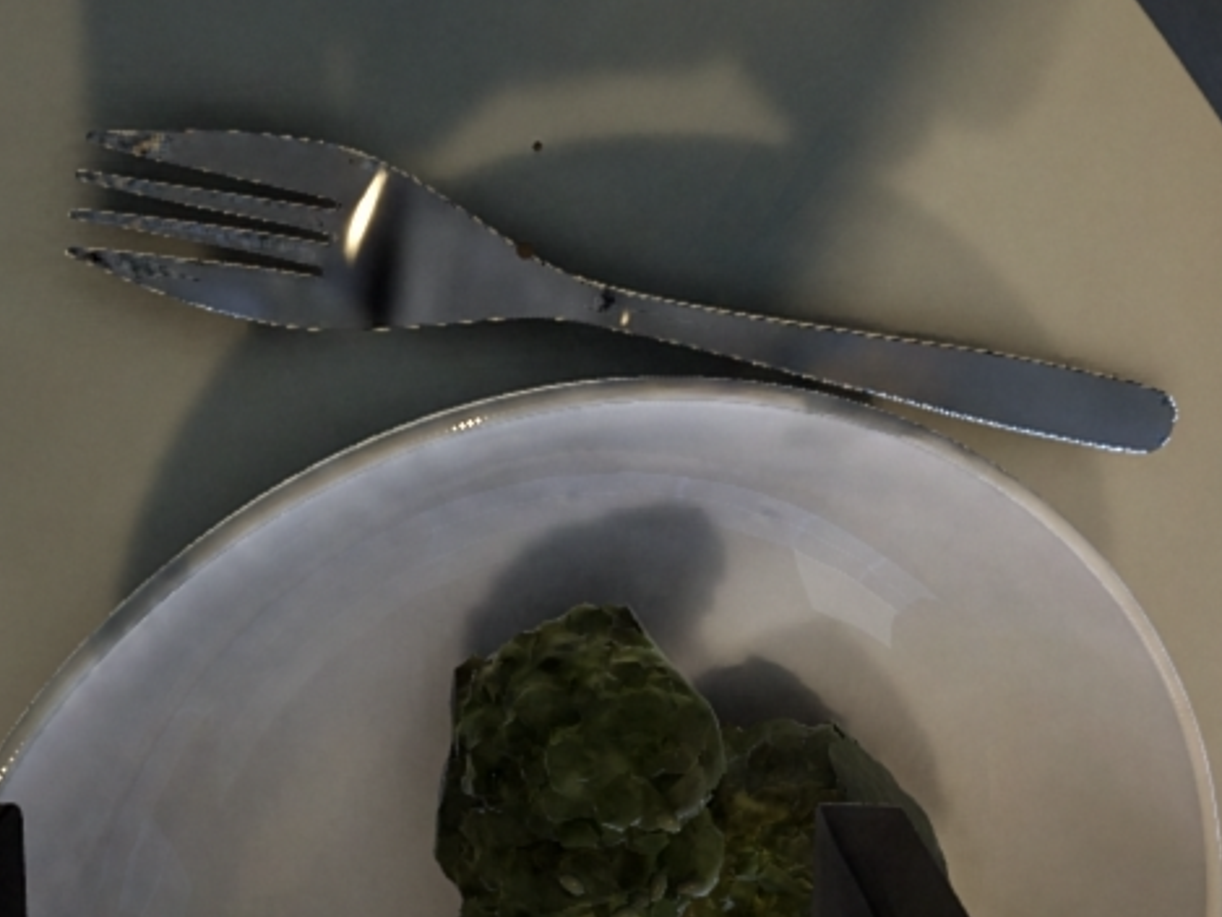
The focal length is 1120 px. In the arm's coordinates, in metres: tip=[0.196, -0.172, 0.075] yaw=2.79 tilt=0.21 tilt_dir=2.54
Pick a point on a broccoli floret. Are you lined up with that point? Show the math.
Broccoli floret: at (540, 725)
Where the gripper would land: (387, 590)
Gap right in the picture ≈ 0.018 m
Gap up in the picture ≈ -0.008 m
Picture right, in the arm's axes = (cos(yaw), sin(yaw)) = (cos(2.79), sin(2.79)) = (-0.939, 0.344)
Picture up, in the arm's axes = (-sin(yaw), cos(yaw)) = (-0.344, -0.939)
Move = gap right × picture right + gap up × picture up = 0.018 × (-0.939, 0.344) + (-0.008) × (-0.344, -0.939) = (-0.014, 0.014) m
New position = tip + move = (0.196, -0.172) + (-0.014, 0.014) = (0.182, -0.158) m
Distance to move = √((-0.014)² + 0.014²) = 0.01980 m
Lined up (within 0.02 m)? 0.01980 < 0.02, so yes
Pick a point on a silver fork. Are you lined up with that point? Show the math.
Silver fork: at (386, 246)
Where the gripper would land: (387, 590)
Gap right in the picture ≈ 0.002 m
Gap up in the picture ≈ 0.053 m
Picture right, in the arm's axes = (cos(yaw), sin(yaw)) = (cos(2.79), sin(2.79)) = (-0.939, 0.344)
Picture up, in the arm's axes = (-sin(yaw), cos(yaw)) = (-0.344, -0.939)
Move = gap right × picture right + gap up × picture up = 0.002 × (-0.939, 0.344) + 0.053 × (-0.344, -0.939) = (-0.020, -0.049) m
New position = tip + move = (0.196, -0.172) + (-0.020, -0.049) = (0.176, -0.221) m
Distance to move = √((-0.020)² + (-0.049)²) = 0.053 m
Lined up (within 0.02 m)? 0.053 ≥ 0.02, so no
